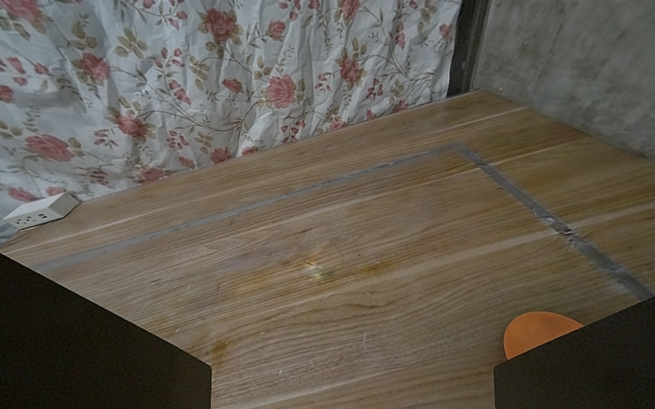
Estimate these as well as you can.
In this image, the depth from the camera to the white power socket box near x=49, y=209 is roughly 0.666 m.
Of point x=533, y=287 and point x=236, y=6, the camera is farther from point x=236, y=6.
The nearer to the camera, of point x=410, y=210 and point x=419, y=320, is point x=419, y=320.
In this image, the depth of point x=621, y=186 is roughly 0.338 m.
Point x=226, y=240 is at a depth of 0.462 m.
